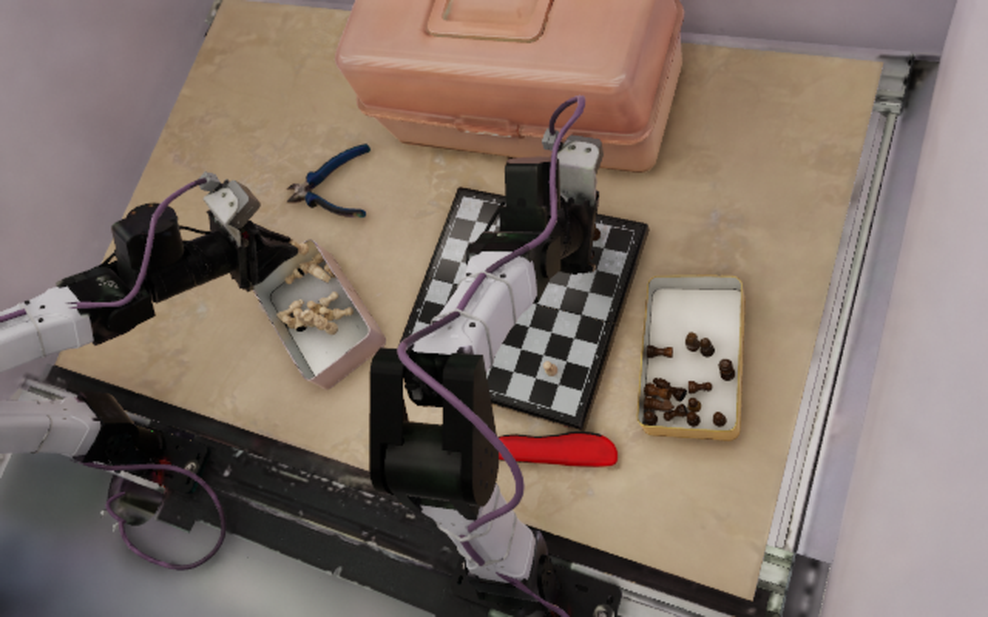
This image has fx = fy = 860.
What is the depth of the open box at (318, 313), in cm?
120.8
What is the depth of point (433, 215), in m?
1.253
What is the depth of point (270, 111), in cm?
141.5
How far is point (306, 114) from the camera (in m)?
1.389
